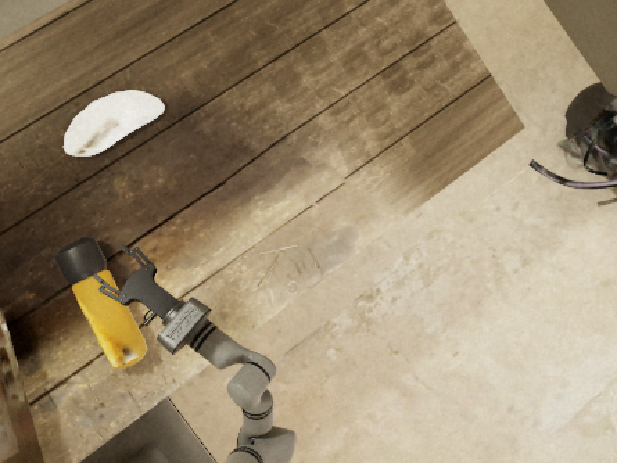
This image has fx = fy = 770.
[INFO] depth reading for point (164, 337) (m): 1.29
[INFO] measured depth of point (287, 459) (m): 1.49
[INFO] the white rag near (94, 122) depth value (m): 1.62
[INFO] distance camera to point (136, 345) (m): 1.57
